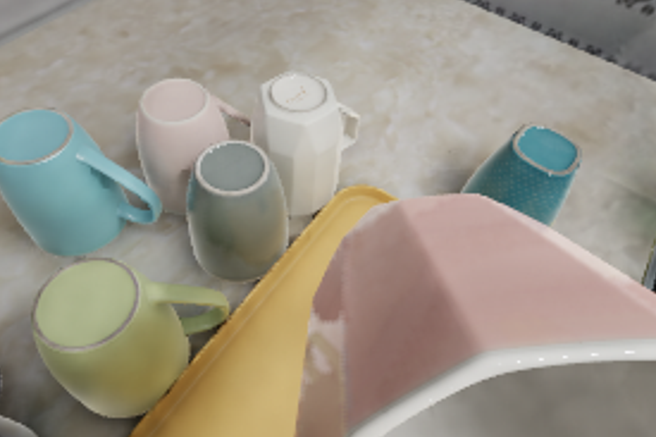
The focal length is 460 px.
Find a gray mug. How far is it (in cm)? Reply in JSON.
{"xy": [244, 225], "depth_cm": 32.6}
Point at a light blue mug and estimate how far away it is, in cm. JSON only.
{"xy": [67, 180], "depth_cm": 32.9}
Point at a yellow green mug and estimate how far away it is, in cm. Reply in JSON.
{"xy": [89, 306], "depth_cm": 25.9}
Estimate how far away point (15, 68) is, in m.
0.513
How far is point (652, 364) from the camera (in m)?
0.099
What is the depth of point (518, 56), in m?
0.597
